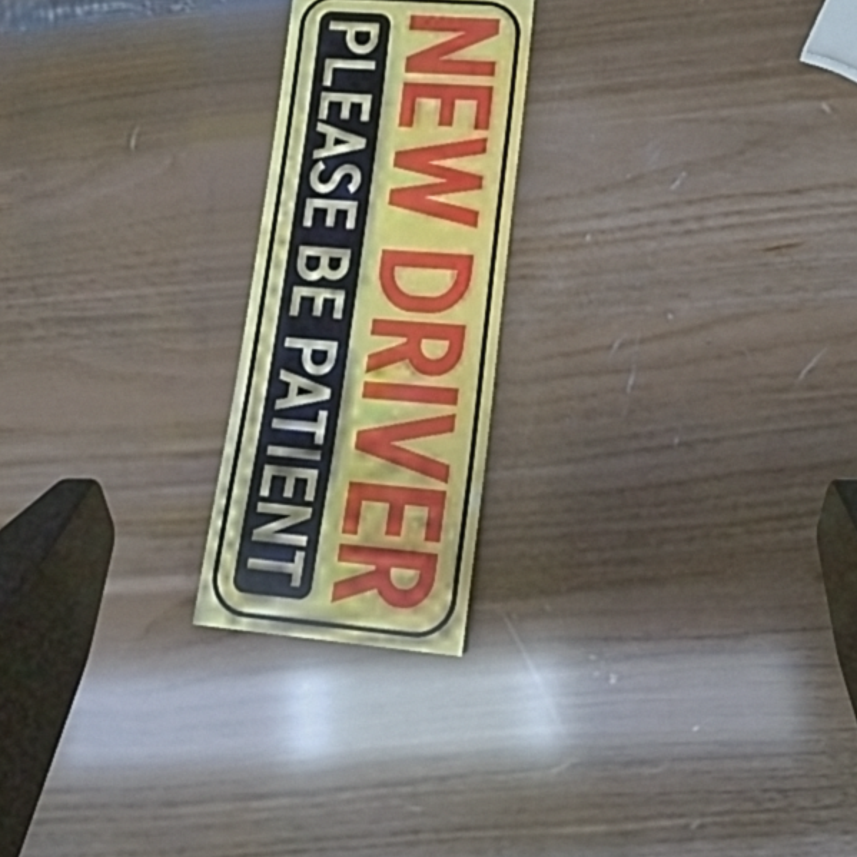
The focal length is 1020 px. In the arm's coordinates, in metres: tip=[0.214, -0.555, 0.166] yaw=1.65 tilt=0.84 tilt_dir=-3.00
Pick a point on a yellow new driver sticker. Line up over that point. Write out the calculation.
Yellow new driver sticker: at (361, 348)
Spot straight below the gripper: (534, 535)
Offset right in the image ≈ -0.067 m
Offset up in the image ≈ 0.073 m
Image right, in the arm's axes = (cos(yaw), sin(yaw)) = (cos(1.65), sin(1.65)) = (-0.079, 0.997)
Image up, in the arm's axes = (-sin(yaw), cos(yaw)) = (-0.997, -0.079)
Move = offset right · image right + offset up · image up = -0.067 · (-0.079, 0.997) + 0.073 · (-0.997, -0.079) = (-0.067, -0.073) m
New position = tip + move = (0.214, -0.555) + (-0.067, -0.073) = (0.147, -0.628) m
Distance to move = √((-0.067)² + (-0.073)²) = 0.099 m
Lined up before the move (within 0.02 m)? 0.099 ≥ 0.02, so no
